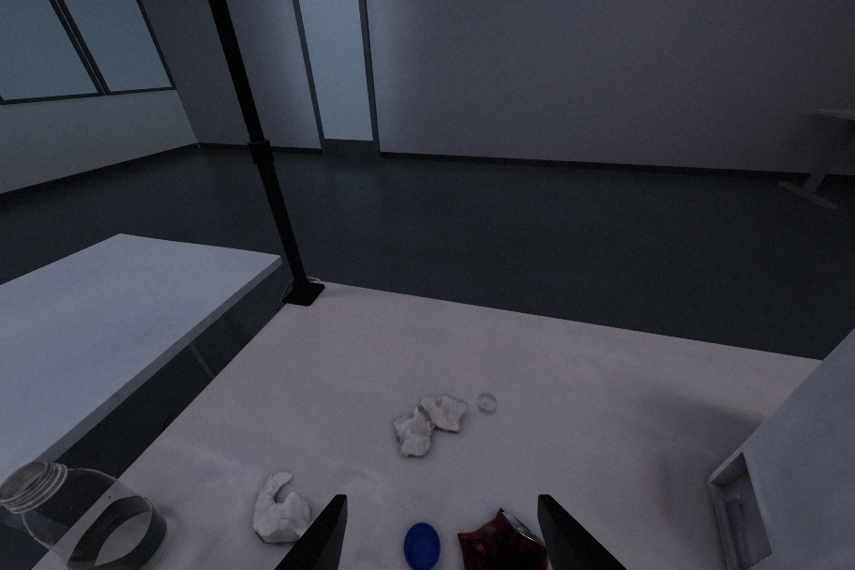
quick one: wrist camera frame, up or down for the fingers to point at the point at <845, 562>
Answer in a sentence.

As shown by the wrist cam, the gripper reaches the point at <845, 562> in aim by moving down.

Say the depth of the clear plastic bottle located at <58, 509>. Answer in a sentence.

The range from the camera to the clear plastic bottle located at <58, 509> is 243 mm.

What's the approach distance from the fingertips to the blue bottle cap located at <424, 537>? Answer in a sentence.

In the pointing direction, the distance still to close between the jaws and the blue bottle cap located at <424, 537> is 204 mm.

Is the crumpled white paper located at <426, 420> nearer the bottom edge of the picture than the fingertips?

No.

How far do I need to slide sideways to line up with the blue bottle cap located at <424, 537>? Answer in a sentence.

Measured sideways from the fingers, the position of the blue bottle cap located at <424, 537> is 5 mm to the left.

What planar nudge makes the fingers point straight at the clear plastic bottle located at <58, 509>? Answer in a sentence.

The lateral and vertical move bringing the gripper in line with the clear plastic bottle located at <58, 509> is 302 mm to the left and 120 mm down.

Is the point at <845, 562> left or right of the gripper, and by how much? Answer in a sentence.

In the left-right direction, the point at <845, 562> is displaced from the claw by 284 mm to the right.

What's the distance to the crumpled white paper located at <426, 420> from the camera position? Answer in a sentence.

The crumpled white paper located at <426, 420> has a depth from the camera of 442 mm.

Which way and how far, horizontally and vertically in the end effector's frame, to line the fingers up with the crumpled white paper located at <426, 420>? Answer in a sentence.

To line the gripper up with the crumpled white paper located at <426, 420> in its own frame, it should move 1 mm to the left and 173 mm down.

